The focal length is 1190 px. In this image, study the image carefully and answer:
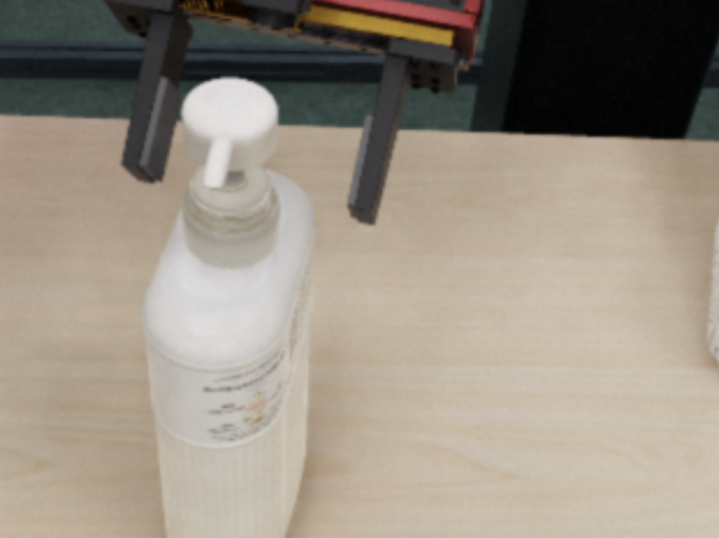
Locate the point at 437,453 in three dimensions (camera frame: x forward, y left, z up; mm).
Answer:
(608, -40, -94)

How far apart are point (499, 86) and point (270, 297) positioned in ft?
2.081

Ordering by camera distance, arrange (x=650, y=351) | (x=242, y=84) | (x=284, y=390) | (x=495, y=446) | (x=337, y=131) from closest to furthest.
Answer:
1. (x=242, y=84)
2. (x=284, y=390)
3. (x=495, y=446)
4. (x=650, y=351)
5. (x=337, y=131)

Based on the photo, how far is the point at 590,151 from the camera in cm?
76.8

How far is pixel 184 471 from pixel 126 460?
11.2cm

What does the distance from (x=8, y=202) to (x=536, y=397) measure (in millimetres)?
324

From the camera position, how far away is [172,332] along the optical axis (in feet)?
1.419

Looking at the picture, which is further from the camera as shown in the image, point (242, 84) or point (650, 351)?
point (650, 351)

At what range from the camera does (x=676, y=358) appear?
658 millimetres

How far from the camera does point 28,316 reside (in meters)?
0.652

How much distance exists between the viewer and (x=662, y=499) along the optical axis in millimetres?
597

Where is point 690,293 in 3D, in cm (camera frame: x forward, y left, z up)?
(69.1, -19.5, -1.4)

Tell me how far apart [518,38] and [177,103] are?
520mm

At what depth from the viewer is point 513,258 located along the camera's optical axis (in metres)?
0.701

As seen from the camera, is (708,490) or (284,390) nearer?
(284,390)

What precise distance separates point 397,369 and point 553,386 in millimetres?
85

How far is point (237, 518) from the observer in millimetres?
517

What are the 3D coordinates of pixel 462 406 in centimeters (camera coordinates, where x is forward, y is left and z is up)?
(62.8, -5.5, -7.3)

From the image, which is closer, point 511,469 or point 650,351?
point 511,469

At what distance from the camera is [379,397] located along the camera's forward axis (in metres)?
0.629

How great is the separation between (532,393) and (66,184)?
0.990 feet

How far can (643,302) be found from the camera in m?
0.684

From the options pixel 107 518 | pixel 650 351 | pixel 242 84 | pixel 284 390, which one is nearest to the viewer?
pixel 242 84
